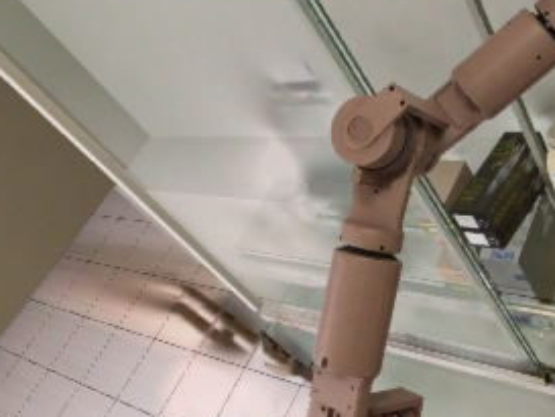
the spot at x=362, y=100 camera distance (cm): 62.5
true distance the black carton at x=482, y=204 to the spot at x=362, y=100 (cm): 63.6
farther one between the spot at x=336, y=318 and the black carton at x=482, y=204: black carton at x=482, y=204
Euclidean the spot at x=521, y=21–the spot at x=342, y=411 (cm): 42.7
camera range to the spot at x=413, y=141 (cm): 64.4
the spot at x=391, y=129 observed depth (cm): 60.8
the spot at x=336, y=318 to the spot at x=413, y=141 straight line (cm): 19.0
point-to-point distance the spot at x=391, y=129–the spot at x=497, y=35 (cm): 16.2
